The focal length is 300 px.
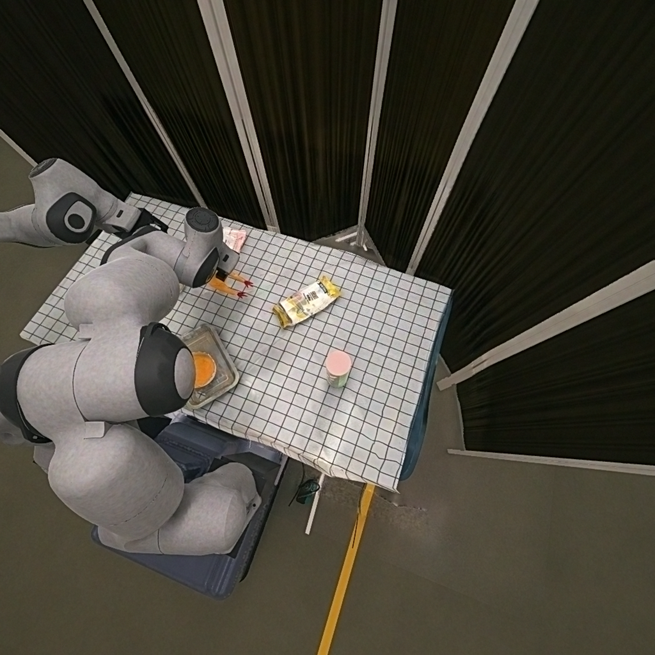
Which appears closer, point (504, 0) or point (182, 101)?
point (504, 0)

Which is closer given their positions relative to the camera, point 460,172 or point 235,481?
point 235,481

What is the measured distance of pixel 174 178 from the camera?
60.72 inches

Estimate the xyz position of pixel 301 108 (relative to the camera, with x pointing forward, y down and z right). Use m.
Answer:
(1.051, -0.764, -0.090)

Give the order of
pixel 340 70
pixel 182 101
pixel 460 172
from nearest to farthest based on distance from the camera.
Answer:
1. pixel 460 172
2. pixel 340 70
3. pixel 182 101

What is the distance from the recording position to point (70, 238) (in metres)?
0.670

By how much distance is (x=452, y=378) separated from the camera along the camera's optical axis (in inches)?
58.26

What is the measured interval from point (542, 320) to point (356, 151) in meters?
1.006

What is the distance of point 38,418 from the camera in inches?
13.51

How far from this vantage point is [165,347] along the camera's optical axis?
1.223 feet

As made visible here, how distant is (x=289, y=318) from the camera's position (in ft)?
3.385

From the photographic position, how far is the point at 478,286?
1.002 m

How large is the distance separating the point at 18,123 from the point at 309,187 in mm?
1032

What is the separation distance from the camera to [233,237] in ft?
3.768

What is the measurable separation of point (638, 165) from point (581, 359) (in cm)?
42.2

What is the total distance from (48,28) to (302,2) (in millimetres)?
776

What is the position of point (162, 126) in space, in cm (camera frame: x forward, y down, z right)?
(128.1, -85.3, -70.0)

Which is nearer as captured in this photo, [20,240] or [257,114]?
[20,240]

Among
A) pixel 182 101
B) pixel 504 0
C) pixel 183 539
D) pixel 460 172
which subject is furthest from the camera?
pixel 182 101

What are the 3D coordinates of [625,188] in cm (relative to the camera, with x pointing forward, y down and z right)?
(53.0, -24.5, 52.4)

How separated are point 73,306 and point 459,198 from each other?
0.958 meters

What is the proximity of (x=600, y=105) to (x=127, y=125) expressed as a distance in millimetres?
1518

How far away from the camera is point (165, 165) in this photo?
1.452 metres
